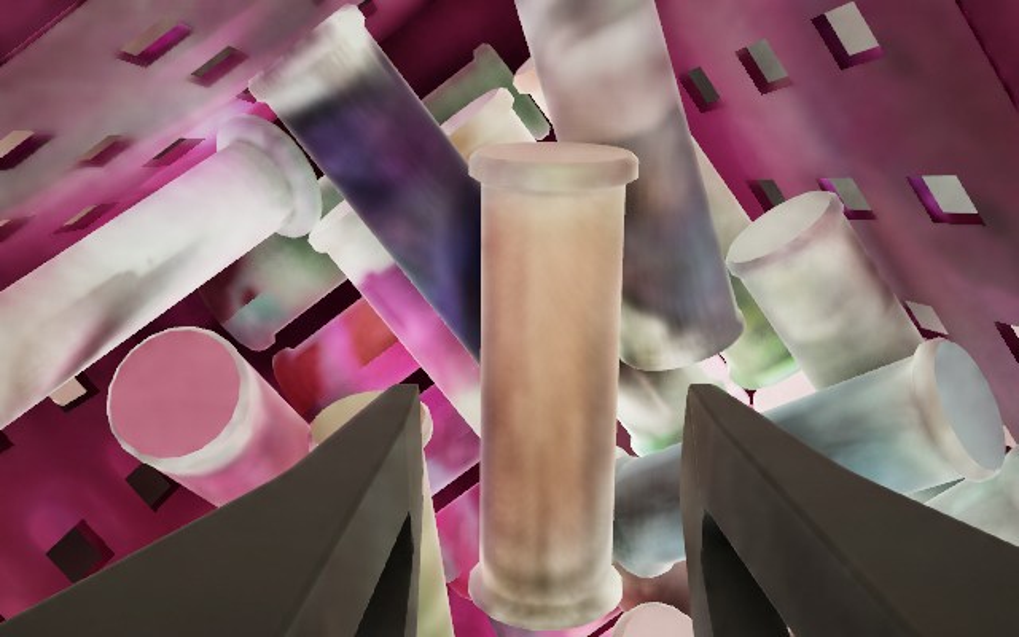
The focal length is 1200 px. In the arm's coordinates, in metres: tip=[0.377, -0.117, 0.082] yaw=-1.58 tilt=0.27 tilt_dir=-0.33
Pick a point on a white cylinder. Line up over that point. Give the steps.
White cylinder: pixel (107, 289)
Going straight down, the gripper lands at: (536, 387)
Gap right in the picture ~ -0.050 m
Gap up in the picture ~ 0.013 m
Picture right, in the arm's axes = (cos(yaw), sin(yaw)) = (cos(-1.58), sin(-1.58)) = (-0.009, -1.000)
Picture up, in the arm's axes = (-sin(yaw), cos(yaw)) = (1.000, -0.009)
Move = gap right * picture right + gap up * picture up = -0.050 * (-0.009, -1.000) + 0.013 * (1.000, -0.009) = (0.013, 0.050) m
Goal = tip + move = (0.377, -0.117) + (0.013, 0.050) = (0.390, -0.067) m
Length of the move = sqrt(0.013**2 + 0.050**2) = 0.052 m
Already lined up (within 0.02 m)? 0.052 >= 0.02, so no
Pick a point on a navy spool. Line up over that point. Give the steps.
Navy spool: pixel (370, 164)
Going straight down, the gripper lands at: (536, 387)
Gap right in the picture ~ -0.019 m
Gap up in the picture ~ 0.027 m
Picture right, in the arm's axes = (cos(yaw), sin(yaw)) = (cos(-1.58), sin(-1.58)) = (-0.009, -1.000)
Picture up, in the arm's axes = (-sin(yaw), cos(yaw)) = (1.000, -0.009)
Move = gap right * picture right + gap up * picture up = -0.019 * (-0.009, -1.000) + 0.027 * (1.000, -0.009) = (0.027, 0.019) m
Goal = tip + move = (0.377, -0.117) + (0.027, 0.019) = (0.404, -0.098) m
Length of the move = sqrt(0.027**2 + 0.019**2) = 0.033 m
Already lined up (within 0.02 m)? 0.033 >= 0.02, so no
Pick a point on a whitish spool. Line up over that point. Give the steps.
Whitish spool: pixel (814, 250)
Going straight down, the gripper lands at: (536, 387)
Gap right in the picture ~ 0.033 m
Gap up in the picture ~ 0.016 m
Picture right, in the arm's axes = (cos(yaw), sin(yaw)) = (cos(-1.58), sin(-1.58)) = (-0.009, -1.000)
Picture up, in the arm's axes = (-sin(yaw), cos(yaw)) = (1.000, -0.009)
Move = gap right * picture right + gap up * picture up = 0.033 * (-0.009, -1.000) + 0.016 * (1.000, -0.009) = (0.016, -0.033) m
Goal = tip + move = (0.377, -0.117) + (0.016, -0.033) = (0.393, -0.150) m
Length of the move = sqrt(0.016**2 + (-0.033)**2) = 0.037 m
Already lined up (within 0.02 m)? 0.037 >= 0.02, so no
